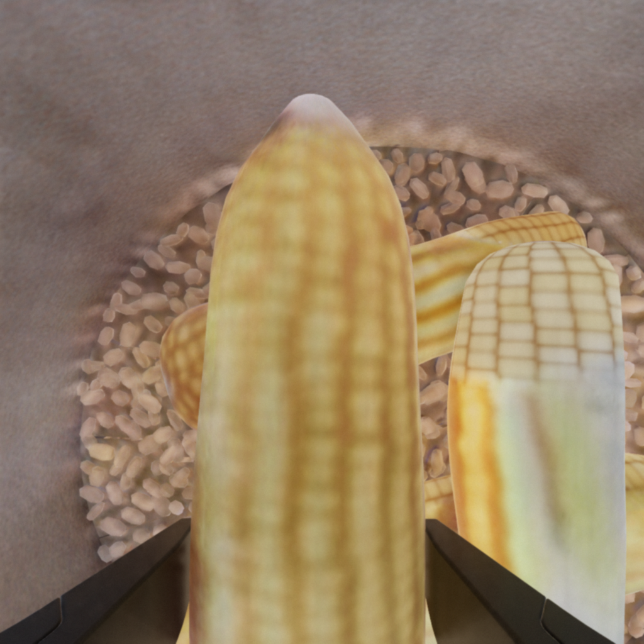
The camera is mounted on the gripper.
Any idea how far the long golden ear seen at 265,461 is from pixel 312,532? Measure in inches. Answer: 0.6
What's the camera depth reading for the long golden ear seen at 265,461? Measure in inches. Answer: 3.0
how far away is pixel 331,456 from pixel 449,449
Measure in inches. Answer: 2.7
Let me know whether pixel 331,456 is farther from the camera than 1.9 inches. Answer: Yep
